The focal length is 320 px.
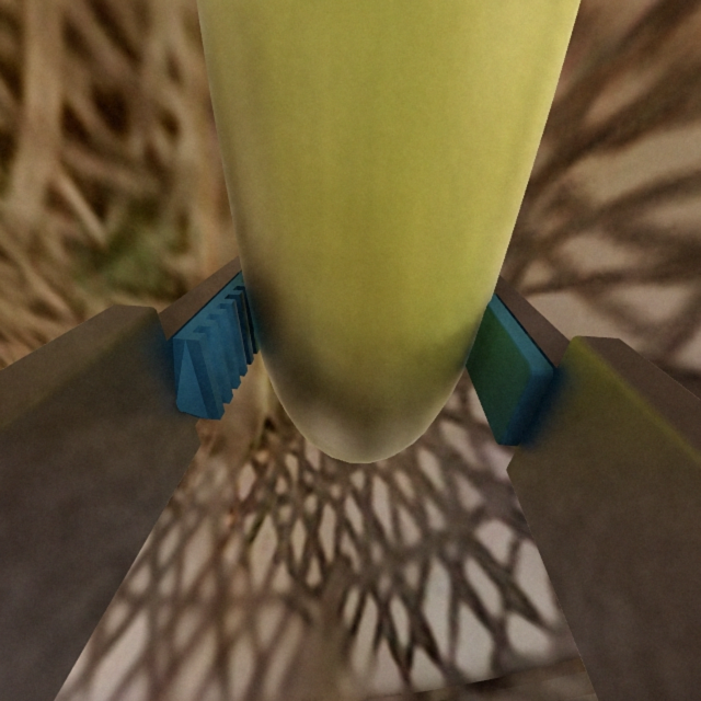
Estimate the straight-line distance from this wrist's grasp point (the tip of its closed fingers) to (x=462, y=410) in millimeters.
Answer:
94

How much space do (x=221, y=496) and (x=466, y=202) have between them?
0.235 meters

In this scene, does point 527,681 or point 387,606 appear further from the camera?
point 387,606

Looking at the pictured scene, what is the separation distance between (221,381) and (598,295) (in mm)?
121

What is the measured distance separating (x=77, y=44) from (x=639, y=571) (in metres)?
0.176

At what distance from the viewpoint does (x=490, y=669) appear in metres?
0.118

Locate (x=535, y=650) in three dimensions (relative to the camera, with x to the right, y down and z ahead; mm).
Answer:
(65, 105, 111)

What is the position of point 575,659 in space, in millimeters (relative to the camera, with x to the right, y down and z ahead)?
(72, 99, 101)

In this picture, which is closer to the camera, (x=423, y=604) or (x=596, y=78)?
(x=596, y=78)

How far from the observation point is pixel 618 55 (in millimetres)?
88

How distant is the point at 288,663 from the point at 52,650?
18.2 centimetres

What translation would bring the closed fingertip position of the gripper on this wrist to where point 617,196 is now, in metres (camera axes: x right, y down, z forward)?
(0.079, -0.028, 0.010)

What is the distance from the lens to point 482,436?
14.2 centimetres

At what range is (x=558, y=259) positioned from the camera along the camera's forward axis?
116 millimetres

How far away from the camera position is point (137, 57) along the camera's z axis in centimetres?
10.0

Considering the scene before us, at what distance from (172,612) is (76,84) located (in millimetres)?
252

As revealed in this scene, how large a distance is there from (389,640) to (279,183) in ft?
0.614

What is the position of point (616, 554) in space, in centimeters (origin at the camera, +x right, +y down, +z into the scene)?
(2.6, 2.0, 3.1)

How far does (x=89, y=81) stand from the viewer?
104mm

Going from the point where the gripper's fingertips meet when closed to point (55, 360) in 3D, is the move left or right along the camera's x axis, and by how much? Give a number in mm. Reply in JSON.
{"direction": "left", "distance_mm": 32}

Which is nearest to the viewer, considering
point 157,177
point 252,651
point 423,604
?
point 157,177

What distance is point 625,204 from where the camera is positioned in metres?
0.096

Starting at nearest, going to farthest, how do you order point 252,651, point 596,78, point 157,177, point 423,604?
1. point 596,78
2. point 157,177
3. point 423,604
4. point 252,651

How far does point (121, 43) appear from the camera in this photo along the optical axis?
0.322ft

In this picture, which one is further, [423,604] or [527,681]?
[423,604]

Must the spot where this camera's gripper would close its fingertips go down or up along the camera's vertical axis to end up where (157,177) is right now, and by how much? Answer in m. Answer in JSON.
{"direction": "up", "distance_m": 0.046}

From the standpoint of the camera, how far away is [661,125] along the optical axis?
85 mm
